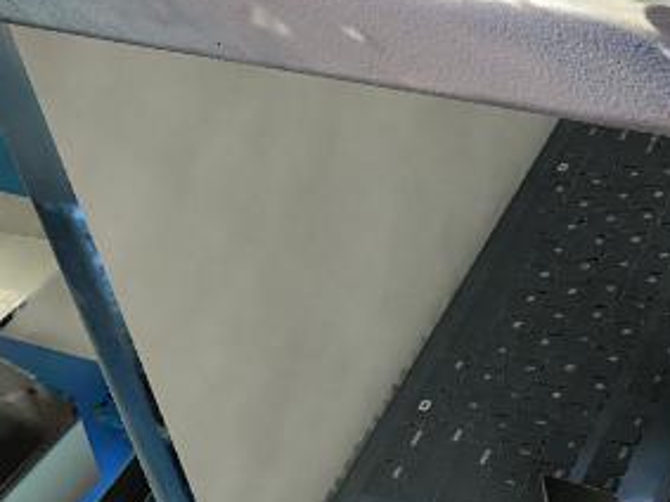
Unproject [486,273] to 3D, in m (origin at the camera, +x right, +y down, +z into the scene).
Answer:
(0.079, 0.012, 0.935)

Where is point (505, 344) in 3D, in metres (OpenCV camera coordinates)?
(0.084, 0.046, 0.887)

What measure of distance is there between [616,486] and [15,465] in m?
0.296

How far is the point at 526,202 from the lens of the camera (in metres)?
0.971

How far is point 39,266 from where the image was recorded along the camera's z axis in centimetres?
87.8

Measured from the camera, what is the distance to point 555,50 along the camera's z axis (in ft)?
1.450

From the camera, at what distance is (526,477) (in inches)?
32.19

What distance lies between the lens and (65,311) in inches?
36.10

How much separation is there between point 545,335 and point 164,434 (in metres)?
0.244

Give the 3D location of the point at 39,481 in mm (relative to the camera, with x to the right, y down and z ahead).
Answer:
(-135, 105, 840)

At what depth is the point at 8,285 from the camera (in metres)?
0.872

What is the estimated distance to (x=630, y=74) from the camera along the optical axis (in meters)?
0.436

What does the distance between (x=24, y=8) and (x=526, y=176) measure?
503mm

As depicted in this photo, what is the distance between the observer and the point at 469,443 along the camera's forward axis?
0.842m

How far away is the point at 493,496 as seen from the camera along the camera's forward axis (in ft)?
2.666
